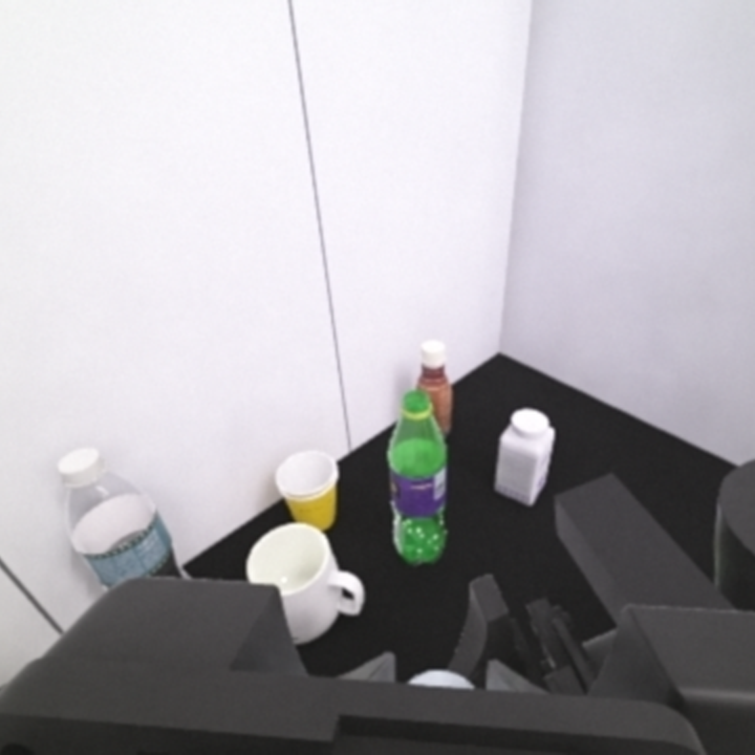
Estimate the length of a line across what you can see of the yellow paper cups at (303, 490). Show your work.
Physical size ≈ 6.8 cm
Opposite edges: (279, 489), (335, 492)
Size in the image = √((335 - 279)² + (492 - 489)²) = 56 px
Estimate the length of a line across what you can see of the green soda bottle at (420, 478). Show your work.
Physical size ≈ 6.0 cm
Opposite edges: (390, 478), (446, 478)
Size in the image = 446 - 390 = 56 px
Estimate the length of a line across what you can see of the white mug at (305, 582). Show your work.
Physical size ≈ 11.5 cm
Opposite edges: (269, 532), (333, 621)
Size in the image = √((333 - 269)² + (621 - 532)²) = 110 px
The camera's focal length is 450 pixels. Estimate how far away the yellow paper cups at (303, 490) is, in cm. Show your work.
Distance from the camera = focal length × physical size / size in the image = 450 × 6.8 / 56 = 54.6 cm
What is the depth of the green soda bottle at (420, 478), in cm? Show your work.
Distance from the camera = focal length × physical size / size in the image = 450 × 6.0 / 56 = 48.2 cm
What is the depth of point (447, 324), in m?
0.794
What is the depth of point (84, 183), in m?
0.353
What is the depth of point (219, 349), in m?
0.489
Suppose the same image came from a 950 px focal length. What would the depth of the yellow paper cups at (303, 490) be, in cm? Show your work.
Distance from the camera = focal length × physical size / size in the image = 950 × 6.8 / 56 = 115.4 cm
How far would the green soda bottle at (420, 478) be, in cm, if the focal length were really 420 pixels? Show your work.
Distance from the camera = focal length × physical size / size in the image = 420 × 6.0 / 56 = 45.0 cm
